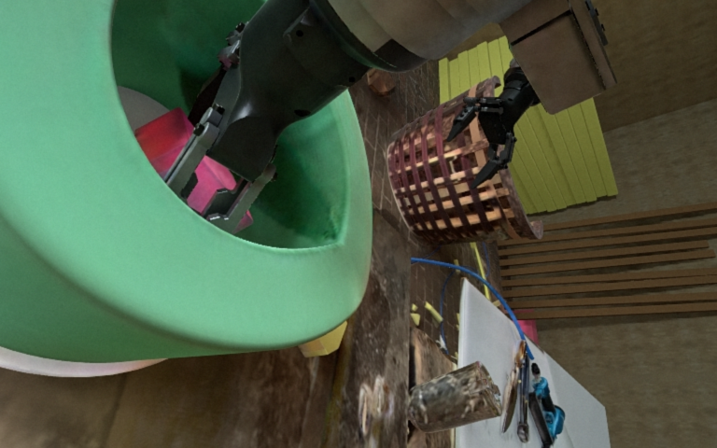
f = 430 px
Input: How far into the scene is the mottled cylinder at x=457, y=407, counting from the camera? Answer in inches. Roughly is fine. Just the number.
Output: 25
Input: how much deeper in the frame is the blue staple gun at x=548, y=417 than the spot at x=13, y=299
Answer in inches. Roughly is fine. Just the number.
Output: 40
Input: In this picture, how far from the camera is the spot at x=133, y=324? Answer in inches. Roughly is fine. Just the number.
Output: 5
